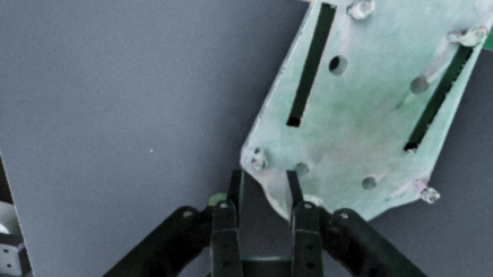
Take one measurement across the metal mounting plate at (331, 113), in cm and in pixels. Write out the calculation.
True span ≈ 14.6 cm
Edge pixels: (299, 26), (462, 93)
Span in pixels = sqrt((462 - 299)^2 + (93 - 26)^2) = 176 px
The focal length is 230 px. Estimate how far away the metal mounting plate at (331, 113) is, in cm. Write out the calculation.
Depth = focal length * true span / span in pixels = 230 * 14.6 / 176 = 19.1 cm
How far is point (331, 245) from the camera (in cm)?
12.3
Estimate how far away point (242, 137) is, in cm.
23.3
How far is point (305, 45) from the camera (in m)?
0.18
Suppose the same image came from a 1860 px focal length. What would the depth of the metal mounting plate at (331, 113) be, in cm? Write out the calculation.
Depth = focal length * true span / span in pixels = 1860 * 14.6 / 176 = 154.3 cm
